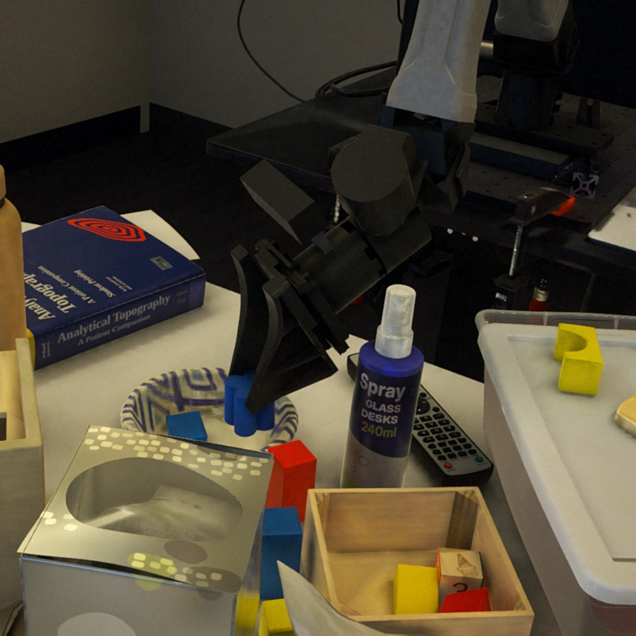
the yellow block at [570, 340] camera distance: 82.9 centimetres
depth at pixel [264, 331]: 85.0 centimetres
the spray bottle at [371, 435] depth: 78.4 centimetres
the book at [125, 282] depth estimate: 104.1 centimetres
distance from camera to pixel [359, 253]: 80.0 centimetres
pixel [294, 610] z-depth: 57.8 centimetres
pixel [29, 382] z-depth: 68.9 centimetres
